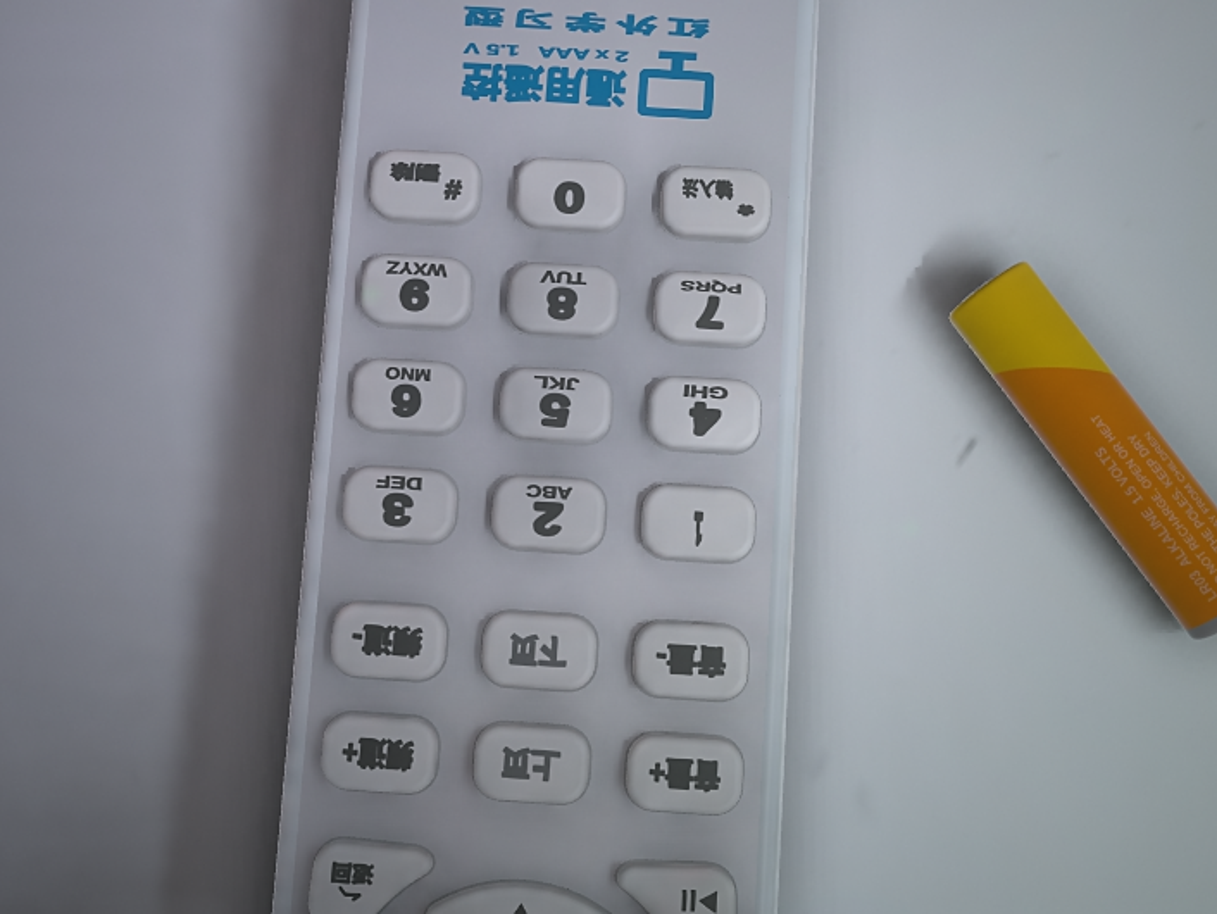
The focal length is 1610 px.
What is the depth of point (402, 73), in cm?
16.2
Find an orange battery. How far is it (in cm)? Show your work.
Pixel: (1138, 471)
Edges: (1075, 484), (1153, 424)
Size in pixels = √((1153 − 1075)² + (484 − 424)²) = 98 px
Real size ≈ 1.0 cm
Depth = focal length × real size ÷ size in pixels = 1610 × 1.0 ÷ 98 = 16.4 cm
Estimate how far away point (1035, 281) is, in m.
0.17
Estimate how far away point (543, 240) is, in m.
0.16
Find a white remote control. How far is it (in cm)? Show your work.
Pixel: (497, 571)
Edges: (315, 419), (797, 441)
Size in pixels = √((797 − 315)² + (441 − 419)²) = 483 px
Real size ≈ 4.7 cm
Depth = focal length × real size ÷ size in pixels = 1610 × 4.7 ÷ 483 = 15.7 cm
